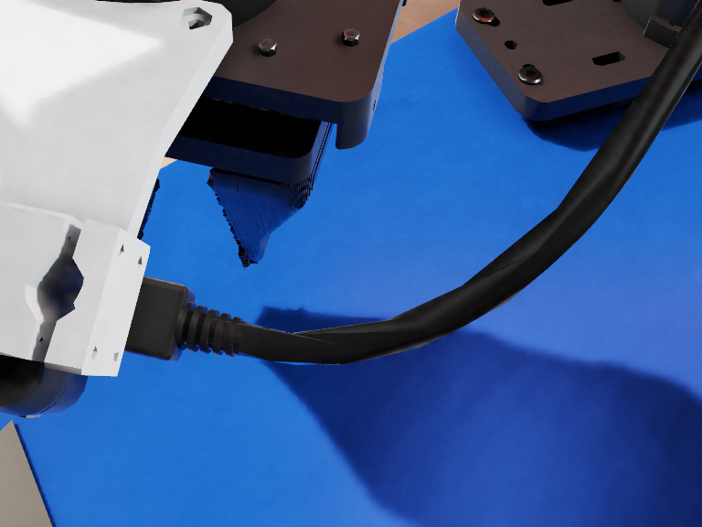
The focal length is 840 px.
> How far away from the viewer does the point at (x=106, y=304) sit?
Close to 4.3 inches.
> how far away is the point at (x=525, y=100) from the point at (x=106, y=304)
~10.0 inches
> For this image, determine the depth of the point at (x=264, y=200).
Looks like 7.1 inches.
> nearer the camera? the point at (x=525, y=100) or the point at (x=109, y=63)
the point at (x=109, y=63)
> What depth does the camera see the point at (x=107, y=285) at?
4.2 inches from the camera.
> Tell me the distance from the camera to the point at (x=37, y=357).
4.3 inches or so.
